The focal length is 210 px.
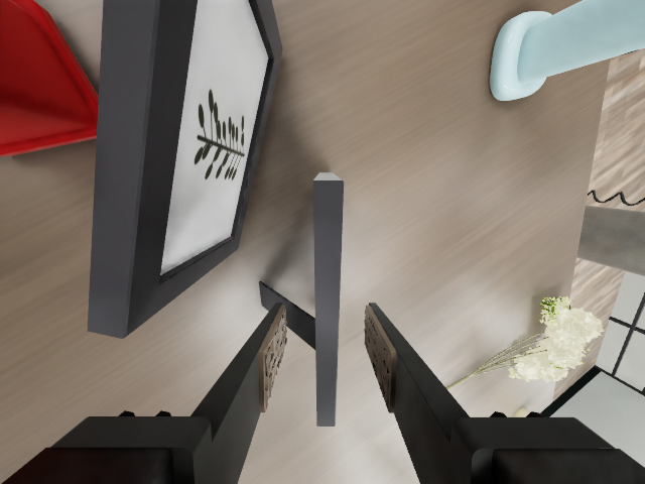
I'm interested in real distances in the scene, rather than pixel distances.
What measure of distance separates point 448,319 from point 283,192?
32.3cm

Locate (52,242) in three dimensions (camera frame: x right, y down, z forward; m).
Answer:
(-0.182, 0.000, 0.139)

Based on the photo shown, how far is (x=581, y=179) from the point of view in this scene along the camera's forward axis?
32.2cm

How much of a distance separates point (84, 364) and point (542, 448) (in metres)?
0.28

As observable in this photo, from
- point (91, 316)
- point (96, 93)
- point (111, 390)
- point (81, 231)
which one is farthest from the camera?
point (111, 390)

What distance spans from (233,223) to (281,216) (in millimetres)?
43

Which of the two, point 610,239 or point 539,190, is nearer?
point 539,190

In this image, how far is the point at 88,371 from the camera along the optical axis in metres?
0.17

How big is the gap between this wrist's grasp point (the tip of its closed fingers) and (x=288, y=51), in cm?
18.8

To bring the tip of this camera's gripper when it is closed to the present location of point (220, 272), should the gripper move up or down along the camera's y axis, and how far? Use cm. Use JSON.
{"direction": "up", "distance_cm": 2.1}

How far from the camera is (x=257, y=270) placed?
194 mm

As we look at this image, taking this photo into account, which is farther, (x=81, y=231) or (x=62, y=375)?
(x=62, y=375)

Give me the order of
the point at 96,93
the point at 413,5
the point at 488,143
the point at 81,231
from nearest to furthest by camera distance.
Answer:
the point at 96,93 < the point at 81,231 < the point at 413,5 < the point at 488,143

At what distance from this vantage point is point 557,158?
0.29m

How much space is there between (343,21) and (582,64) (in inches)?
7.76

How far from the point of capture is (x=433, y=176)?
0.742 feet

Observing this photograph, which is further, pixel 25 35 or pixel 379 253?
pixel 379 253

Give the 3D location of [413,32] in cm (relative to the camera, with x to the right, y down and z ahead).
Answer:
(7.6, -17.4, 17.1)

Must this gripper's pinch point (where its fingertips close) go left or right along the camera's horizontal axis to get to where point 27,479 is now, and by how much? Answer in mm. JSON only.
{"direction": "left", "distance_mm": 48}

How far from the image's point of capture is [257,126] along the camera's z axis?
14.1cm

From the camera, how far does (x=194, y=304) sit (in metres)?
0.18

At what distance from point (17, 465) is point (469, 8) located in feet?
1.83

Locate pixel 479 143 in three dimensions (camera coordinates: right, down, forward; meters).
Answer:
(0.177, -0.111, 0.232)

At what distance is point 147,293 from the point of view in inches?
3.00

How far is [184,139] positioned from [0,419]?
0.28 m

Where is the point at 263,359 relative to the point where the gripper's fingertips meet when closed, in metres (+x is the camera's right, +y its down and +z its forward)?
(-0.023, -0.006, -0.046)

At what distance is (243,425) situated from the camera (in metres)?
0.06
